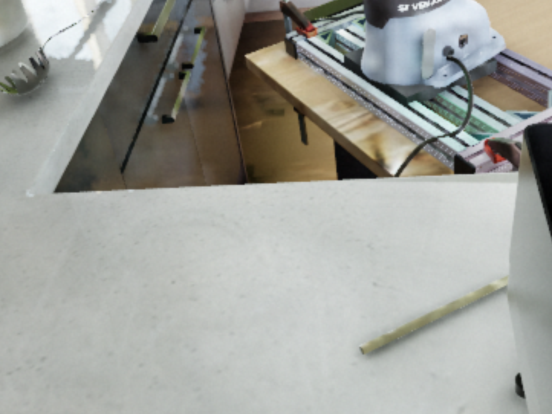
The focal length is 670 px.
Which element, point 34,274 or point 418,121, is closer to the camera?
point 34,274

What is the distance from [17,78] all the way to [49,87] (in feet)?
0.17

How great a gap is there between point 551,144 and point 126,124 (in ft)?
2.65

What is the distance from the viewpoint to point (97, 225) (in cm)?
66.4

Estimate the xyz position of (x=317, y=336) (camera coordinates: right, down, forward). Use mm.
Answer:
(31, 100, 529)

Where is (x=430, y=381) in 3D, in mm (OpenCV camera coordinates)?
(109, 123, 488)

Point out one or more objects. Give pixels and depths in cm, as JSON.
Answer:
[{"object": "cabinet door", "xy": [161, 135], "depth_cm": 125.2}]

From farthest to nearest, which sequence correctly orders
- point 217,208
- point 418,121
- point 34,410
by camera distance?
1. point 418,121
2. point 217,208
3. point 34,410

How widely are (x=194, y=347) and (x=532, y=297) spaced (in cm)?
27.3

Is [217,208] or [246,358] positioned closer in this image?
[246,358]

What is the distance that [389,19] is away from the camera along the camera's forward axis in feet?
3.14

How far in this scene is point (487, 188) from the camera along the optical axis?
2.078 feet

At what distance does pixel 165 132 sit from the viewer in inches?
50.45

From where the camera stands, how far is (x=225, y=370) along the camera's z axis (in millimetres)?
515

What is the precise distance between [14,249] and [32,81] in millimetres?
308

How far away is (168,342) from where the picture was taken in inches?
21.33

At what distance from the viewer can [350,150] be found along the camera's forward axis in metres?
1.02

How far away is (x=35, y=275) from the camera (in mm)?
620
